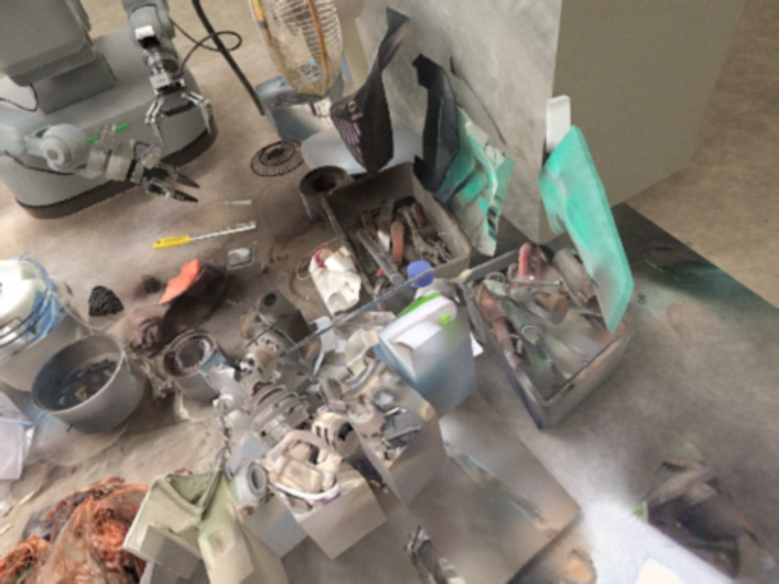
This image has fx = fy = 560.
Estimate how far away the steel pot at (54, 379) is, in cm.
114.4
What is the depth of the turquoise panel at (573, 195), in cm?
90.5
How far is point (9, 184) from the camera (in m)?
1.444
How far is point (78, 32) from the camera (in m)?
1.246
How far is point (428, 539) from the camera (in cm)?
82.7
